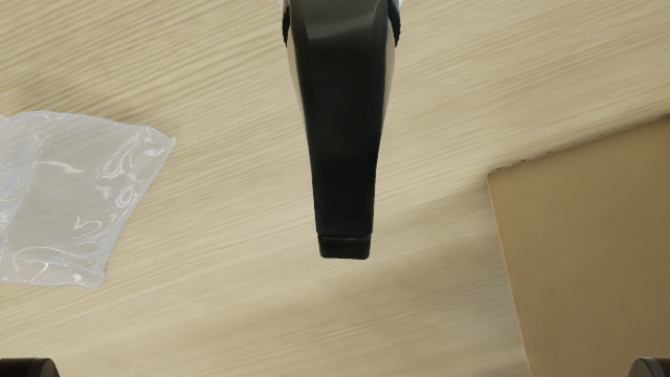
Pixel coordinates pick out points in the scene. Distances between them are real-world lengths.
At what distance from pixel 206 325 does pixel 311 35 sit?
19.38 inches

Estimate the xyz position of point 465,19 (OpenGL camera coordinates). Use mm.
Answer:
(75, 97, -431)

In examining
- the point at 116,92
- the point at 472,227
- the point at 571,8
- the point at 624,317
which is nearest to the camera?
the point at 624,317

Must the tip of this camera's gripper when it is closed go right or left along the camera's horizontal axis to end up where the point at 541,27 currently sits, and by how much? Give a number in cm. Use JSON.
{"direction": "right", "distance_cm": 11.8}

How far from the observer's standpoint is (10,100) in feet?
1.543

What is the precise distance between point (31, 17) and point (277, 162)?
0.570 ft

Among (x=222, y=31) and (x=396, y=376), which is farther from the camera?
(x=396, y=376)

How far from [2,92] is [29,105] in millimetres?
17

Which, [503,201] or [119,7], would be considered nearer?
[119,7]

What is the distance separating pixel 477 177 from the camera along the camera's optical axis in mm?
511

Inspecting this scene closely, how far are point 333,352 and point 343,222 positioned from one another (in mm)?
467

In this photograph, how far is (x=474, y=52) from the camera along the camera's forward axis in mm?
446

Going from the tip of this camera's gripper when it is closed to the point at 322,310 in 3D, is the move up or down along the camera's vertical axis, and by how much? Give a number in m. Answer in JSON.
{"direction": "down", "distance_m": 0.077}

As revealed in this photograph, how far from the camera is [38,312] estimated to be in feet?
2.001

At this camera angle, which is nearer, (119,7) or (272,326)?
(119,7)

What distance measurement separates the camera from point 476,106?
47.1cm

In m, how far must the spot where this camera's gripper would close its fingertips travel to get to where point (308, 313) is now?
0.491

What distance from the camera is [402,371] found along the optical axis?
26.02 inches

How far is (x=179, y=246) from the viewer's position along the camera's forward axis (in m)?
0.558

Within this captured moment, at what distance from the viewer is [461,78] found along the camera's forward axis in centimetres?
45.8

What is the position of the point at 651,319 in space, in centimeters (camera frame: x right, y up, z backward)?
(15.9, -6.6, -37.8)

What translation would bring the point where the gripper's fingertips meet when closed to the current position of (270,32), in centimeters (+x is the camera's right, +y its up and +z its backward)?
(-3.9, 11.1, -31.3)

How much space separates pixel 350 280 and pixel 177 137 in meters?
0.180

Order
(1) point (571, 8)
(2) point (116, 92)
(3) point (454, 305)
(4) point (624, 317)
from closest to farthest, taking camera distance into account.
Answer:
(4) point (624, 317) → (1) point (571, 8) → (2) point (116, 92) → (3) point (454, 305)

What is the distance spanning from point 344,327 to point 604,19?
31.9 cm

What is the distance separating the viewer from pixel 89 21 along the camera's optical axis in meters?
0.433

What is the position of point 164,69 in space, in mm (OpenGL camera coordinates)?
(-103, 72, -455)
